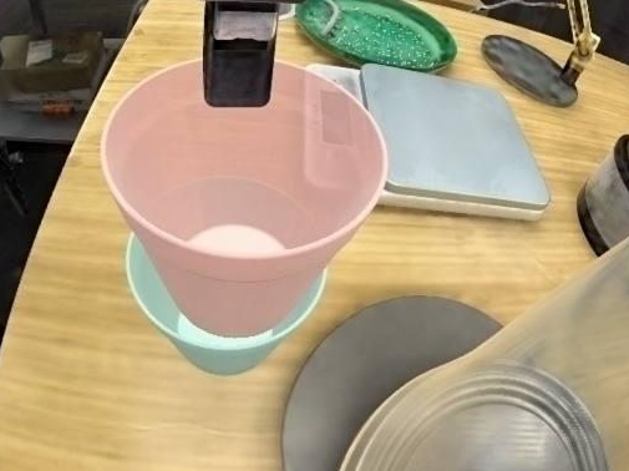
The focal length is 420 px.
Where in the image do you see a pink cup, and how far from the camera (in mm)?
(288,198), 165 mm

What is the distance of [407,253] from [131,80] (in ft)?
0.89

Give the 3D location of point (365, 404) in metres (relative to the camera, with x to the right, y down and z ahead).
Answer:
(0.027, 0.085, 0.197)

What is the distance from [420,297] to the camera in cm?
23.7

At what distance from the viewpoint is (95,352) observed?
19.7 cm

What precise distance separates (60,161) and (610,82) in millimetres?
1449

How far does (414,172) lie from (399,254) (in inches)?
2.28

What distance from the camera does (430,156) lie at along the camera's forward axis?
0.29 metres

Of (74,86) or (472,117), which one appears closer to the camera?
(472,117)

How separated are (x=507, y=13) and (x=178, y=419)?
2.00 meters

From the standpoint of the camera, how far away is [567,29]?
121.6 cm

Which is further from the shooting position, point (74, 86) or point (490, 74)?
point (74, 86)

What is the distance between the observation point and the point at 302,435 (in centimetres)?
18.3

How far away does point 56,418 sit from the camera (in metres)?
0.17

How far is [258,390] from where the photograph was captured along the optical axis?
20.6 centimetres

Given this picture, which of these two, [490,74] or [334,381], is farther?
[490,74]

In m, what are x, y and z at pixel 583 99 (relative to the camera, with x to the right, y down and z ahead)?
(0.376, -0.173, 0.470)

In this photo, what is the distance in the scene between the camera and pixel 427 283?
0.26 m

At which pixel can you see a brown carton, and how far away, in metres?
(74,72), 1.082 metres
